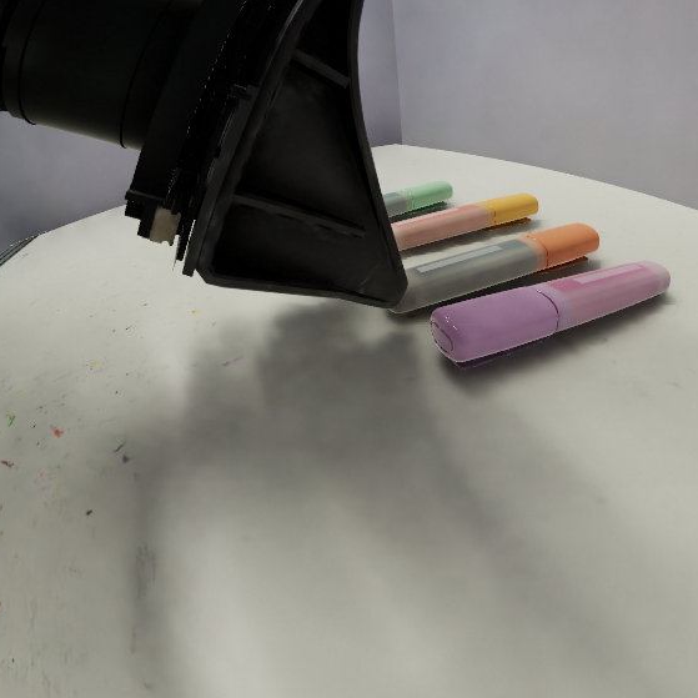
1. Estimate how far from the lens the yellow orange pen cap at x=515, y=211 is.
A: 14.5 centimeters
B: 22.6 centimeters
B
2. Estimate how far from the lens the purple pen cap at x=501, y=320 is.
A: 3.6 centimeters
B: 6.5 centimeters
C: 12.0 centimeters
C
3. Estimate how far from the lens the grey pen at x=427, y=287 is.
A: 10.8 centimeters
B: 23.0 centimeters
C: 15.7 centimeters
C
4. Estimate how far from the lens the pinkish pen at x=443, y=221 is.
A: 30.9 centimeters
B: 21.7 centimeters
B
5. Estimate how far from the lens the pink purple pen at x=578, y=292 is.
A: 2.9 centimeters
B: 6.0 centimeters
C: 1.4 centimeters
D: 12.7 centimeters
D
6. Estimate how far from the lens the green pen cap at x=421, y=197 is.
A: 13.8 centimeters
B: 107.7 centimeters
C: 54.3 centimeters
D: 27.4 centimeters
D
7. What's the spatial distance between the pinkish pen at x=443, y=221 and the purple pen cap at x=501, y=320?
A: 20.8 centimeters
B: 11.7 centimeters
B
